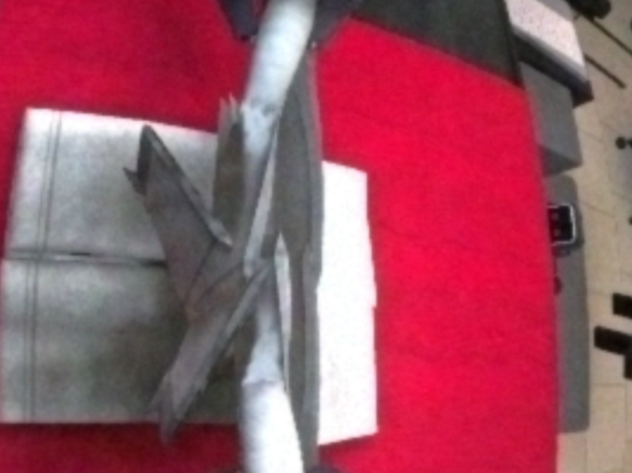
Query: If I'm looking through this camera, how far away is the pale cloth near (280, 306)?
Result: 13.7 centimetres
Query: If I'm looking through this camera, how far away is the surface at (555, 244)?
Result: 54.4 centimetres
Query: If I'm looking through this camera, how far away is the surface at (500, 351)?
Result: 38.7 centimetres
